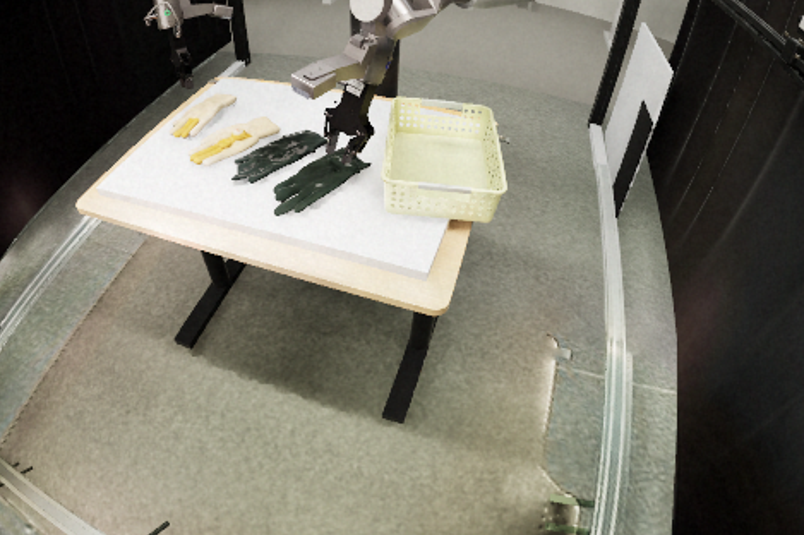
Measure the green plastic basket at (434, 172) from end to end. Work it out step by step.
Actual span ≈ 20.9 cm
Endpoints: (384, 154), (503, 165)
Apparent span = √((503 - 384)² + (165 - 154)²) = 120 px
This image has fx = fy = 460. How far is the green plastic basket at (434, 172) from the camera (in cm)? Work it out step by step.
Distance from the camera = focal length · actual span / apparent span = 460 · 20.9 / 120 = 80.1 cm
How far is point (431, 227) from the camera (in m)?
0.772
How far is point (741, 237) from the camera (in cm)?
84.6
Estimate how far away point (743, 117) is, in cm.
92.4
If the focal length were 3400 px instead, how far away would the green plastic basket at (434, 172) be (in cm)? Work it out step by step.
Distance from the camera = focal length · actual span / apparent span = 3400 · 20.9 / 120 = 592.2 cm
